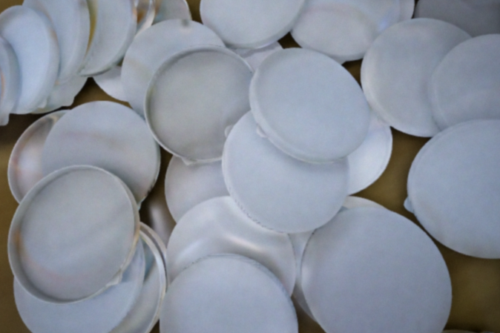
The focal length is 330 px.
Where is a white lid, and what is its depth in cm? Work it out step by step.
Location: (44, 49)
Edge pixels: (16, 6), (41, 108)
Size in pixels = √((41 - 16)² + (108 - 6)²) = 105 px
Physical size ≈ 5.3 cm
Distance from the camera = focal length × physical size / size in pixels = 330 × 5.3 / 105 = 16.7 cm
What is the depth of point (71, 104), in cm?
17.9
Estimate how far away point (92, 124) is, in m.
0.151
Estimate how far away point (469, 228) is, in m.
0.128
